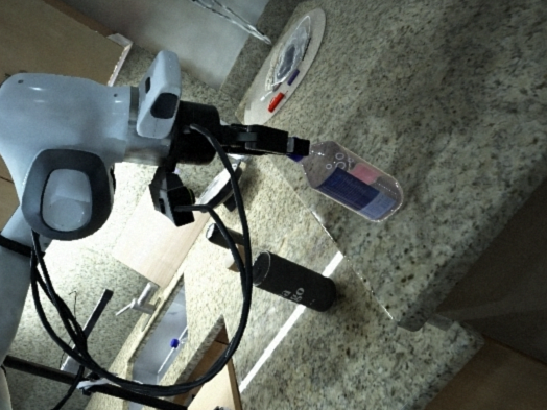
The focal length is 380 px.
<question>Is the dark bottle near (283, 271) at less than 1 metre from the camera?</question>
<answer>Yes</answer>
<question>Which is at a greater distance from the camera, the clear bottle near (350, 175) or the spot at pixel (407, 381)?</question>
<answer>spot at pixel (407, 381)</answer>
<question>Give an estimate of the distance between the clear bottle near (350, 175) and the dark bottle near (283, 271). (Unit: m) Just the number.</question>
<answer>0.288</answer>
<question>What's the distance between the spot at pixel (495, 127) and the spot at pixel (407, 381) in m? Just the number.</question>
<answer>0.374</answer>
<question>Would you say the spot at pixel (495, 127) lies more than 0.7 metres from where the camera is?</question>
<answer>No</answer>
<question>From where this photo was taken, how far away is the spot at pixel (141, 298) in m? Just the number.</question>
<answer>1.672</answer>
